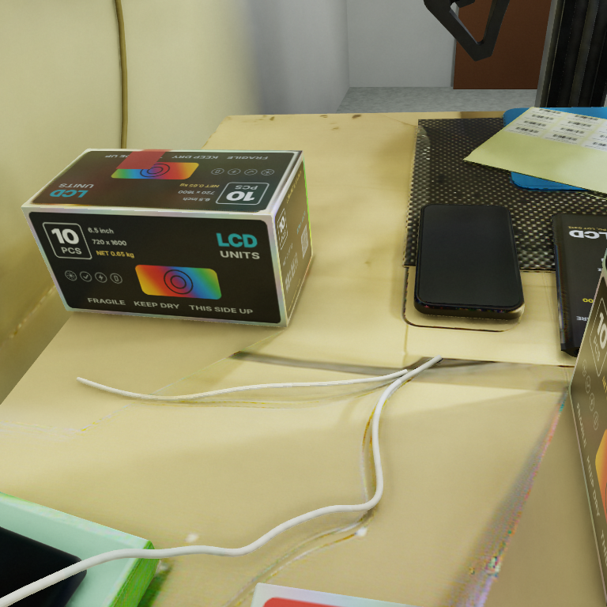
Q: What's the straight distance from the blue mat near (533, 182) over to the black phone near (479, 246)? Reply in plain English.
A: The 3D distance between the blue mat near (533, 182) and the black phone near (479, 246) comes to 135 millimetres.
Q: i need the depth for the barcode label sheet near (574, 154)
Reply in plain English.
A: The z-distance from the camera to the barcode label sheet near (574, 154) is 586 millimetres.
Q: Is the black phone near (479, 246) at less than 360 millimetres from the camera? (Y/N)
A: N
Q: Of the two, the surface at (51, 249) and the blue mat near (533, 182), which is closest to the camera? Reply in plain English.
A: Between the surface at (51, 249) and the blue mat near (533, 182), the one more in the foreground is the surface at (51, 249).
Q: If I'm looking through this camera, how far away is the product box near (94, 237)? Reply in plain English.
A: From where the picture was taken, the product box near (94, 237) is about 408 millimetres away.
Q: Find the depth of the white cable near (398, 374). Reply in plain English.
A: Looking through the camera, the white cable near (398, 374) is about 375 millimetres away.
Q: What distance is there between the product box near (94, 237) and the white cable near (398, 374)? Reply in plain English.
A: distance from the product box near (94, 237) to the white cable near (398, 374) is roughly 229 millimetres
